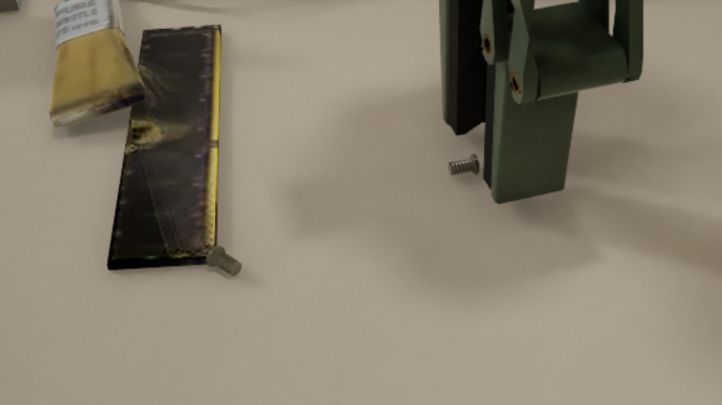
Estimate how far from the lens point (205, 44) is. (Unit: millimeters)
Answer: roughly 410 mm
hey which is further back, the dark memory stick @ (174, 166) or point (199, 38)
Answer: point (199, 38)
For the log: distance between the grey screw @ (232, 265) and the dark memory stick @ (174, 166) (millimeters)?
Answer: roughly 54 mm
